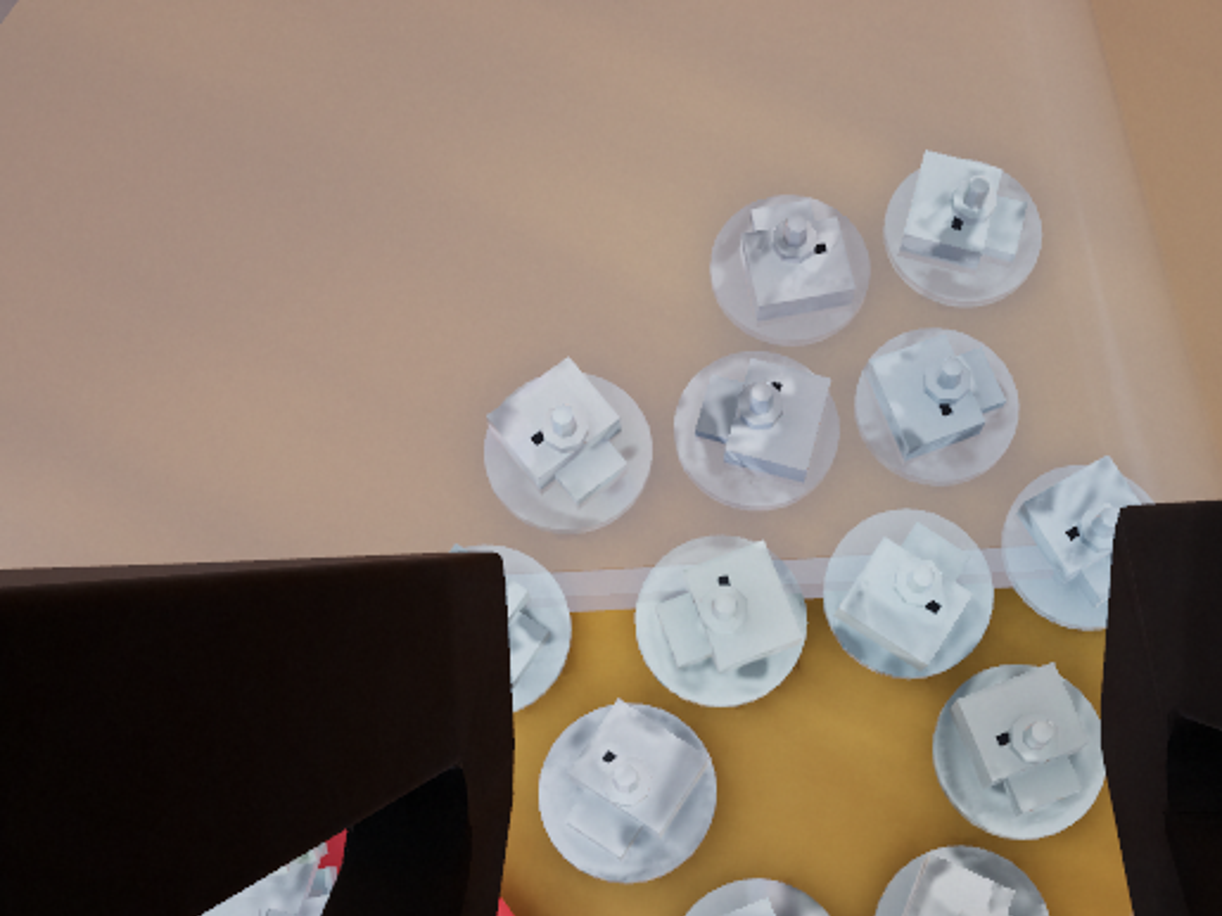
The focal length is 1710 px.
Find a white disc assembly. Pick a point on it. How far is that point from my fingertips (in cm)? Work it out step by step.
Where the fingertips would meet: pixel (806, 647), depth ≈ 9.6 cm
White disc assembly: pixel (611, 791), depth ≈ 29.9 cm
Forward = object depth - fingertip depth = 29.9 - 9.6 = 20.3 cm
Right of the fingertips ≈ -2.9 cm
Down from the fingertips ≈ 4.6 cm
Distance = √(forward² + right² + down²) = √(20.3² + (-2.9)² + 4.6²) = 21.0 cm
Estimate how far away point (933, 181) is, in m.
0.342
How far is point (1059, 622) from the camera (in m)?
0.327
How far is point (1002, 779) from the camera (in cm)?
31.1
